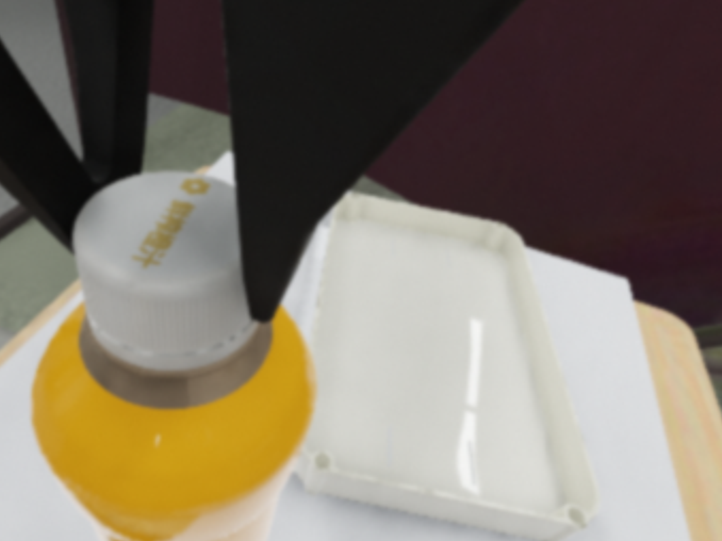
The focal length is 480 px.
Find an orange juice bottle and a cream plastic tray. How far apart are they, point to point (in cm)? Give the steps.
Orange juice bottle: at (99, 418), depth: about 8.3 cm
Cream plastic tray: at (378, 316), depth: about 43.7 cm
Gap in the image plane: about 10.7 cm
Depth gap = 43.7 - 8.3 = 35.4 cm
Total distance = sqrt(gap in the image plane^2 + depth gap^2) = sqrt(10.7^2 + 35.4^2) = 37.0 cm
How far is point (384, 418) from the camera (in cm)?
36.0
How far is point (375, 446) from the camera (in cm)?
34.3
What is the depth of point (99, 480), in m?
0.083
